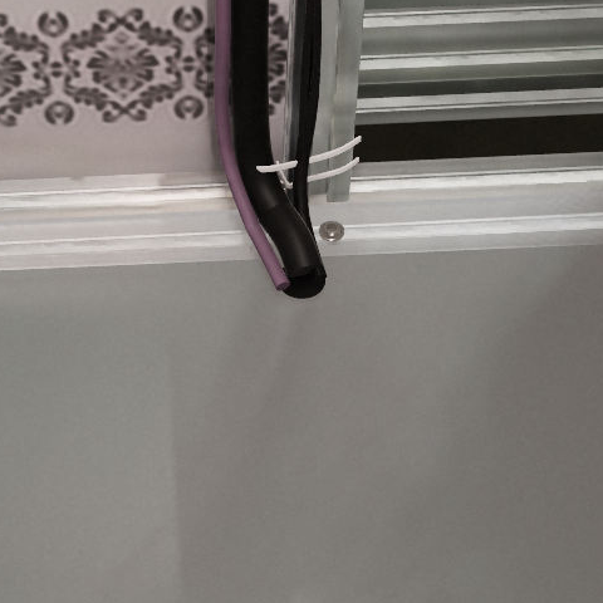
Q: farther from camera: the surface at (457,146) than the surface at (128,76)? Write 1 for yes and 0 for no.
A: 1
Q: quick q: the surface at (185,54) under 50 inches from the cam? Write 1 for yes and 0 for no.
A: 1
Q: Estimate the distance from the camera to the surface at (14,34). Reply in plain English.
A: The distance from the camera to the surface at (14,34) is 40.4 inches.
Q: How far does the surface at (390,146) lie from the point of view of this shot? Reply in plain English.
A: Looking through the camera, the surface at (390,146) is about 86.1 inches away.
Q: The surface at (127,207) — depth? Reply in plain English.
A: The distance from the camera to the surface at (127,207) is 42.9 inches.
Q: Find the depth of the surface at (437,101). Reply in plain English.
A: The distance between the lens and the surface at (437,101) is 46.1 inches.
